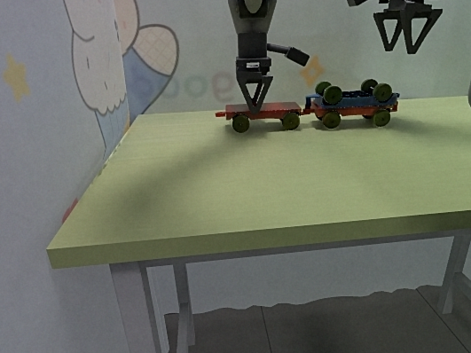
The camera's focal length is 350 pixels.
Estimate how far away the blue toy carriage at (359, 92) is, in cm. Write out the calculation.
True size ≈ 16.2 cm
Endpoints: (307, 95), (391, 91)
Apparent size = √((391 - 307)² + (95 - 91)²) = 84 px
Distance from the camera = focal length · true size / apparent size = 350 · 16.2 / 84 = 67.5 cm
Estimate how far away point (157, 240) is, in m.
0.366
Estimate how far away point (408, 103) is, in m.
0.920
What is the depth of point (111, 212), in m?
0.422
